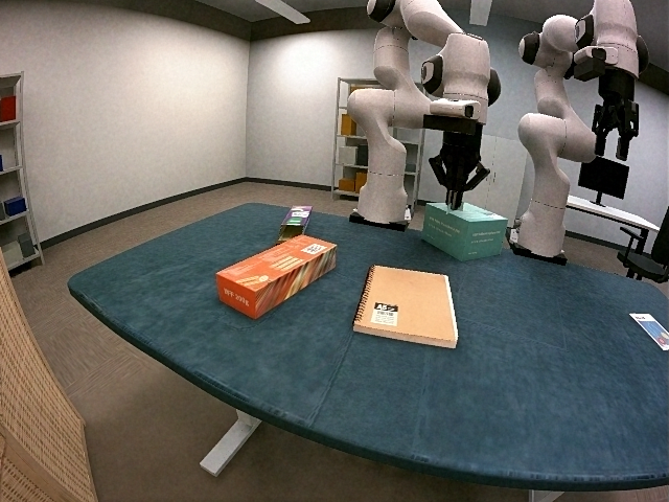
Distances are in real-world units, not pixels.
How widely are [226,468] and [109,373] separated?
0.767 meters

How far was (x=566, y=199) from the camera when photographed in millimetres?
651

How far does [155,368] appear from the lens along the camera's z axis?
1169 mm

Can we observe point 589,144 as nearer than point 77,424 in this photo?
Yes

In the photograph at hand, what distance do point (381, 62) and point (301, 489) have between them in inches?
52.93

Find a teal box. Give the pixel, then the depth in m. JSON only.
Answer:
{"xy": [440, 228], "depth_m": 0.730}

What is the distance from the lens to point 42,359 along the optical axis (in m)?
0.631

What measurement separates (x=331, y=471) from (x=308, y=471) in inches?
3.07

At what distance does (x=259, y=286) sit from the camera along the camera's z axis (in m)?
0.426

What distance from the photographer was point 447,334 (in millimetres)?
402

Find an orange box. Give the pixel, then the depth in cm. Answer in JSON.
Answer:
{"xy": [284, 273], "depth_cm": 46.8}

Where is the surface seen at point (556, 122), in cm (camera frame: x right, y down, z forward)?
(58.8, -33.9, 59.4)

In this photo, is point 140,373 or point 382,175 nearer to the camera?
point 382,175

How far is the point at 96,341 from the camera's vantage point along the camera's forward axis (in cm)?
123.8

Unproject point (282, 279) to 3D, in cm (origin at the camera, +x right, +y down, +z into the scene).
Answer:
(-8.1, 4.5, 46.5)

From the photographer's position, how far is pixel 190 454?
32.09 inches

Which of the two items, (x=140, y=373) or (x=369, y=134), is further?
(x=140, y=373)

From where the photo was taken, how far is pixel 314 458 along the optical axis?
2.879ft

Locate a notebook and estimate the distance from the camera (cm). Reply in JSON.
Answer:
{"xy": [392, 306], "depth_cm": 46.5}

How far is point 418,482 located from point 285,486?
445 mm
